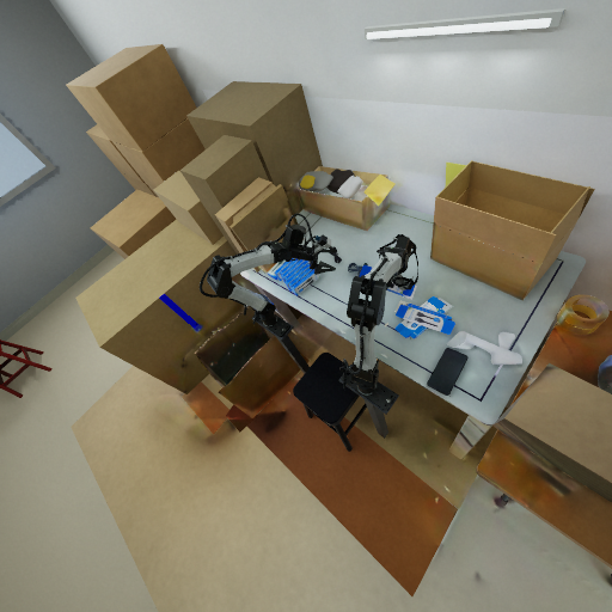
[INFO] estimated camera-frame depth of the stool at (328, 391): 58.3 in
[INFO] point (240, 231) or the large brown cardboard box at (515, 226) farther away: point (240, 231)
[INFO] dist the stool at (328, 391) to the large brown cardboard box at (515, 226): 39.7 in
